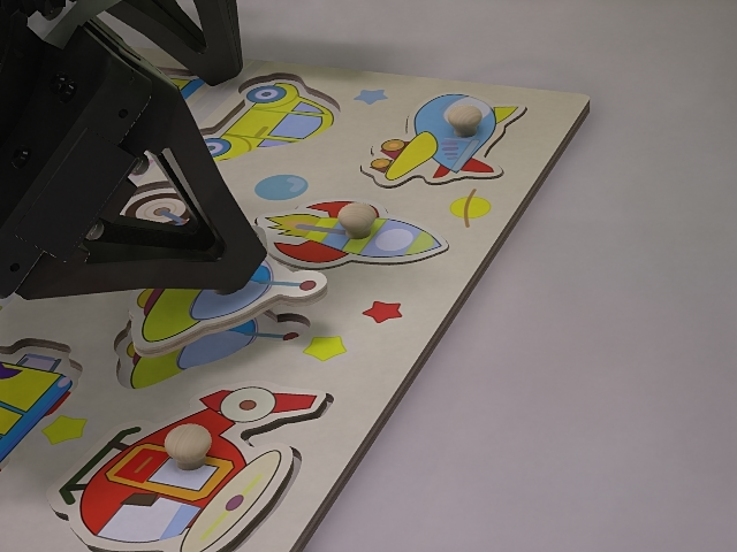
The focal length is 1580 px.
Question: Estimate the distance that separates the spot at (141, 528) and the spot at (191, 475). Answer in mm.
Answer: 24mm

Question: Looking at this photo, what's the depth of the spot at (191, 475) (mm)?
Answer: 430mm

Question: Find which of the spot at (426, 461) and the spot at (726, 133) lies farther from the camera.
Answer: the spot at (726, 133)

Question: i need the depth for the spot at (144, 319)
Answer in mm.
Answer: 463mm

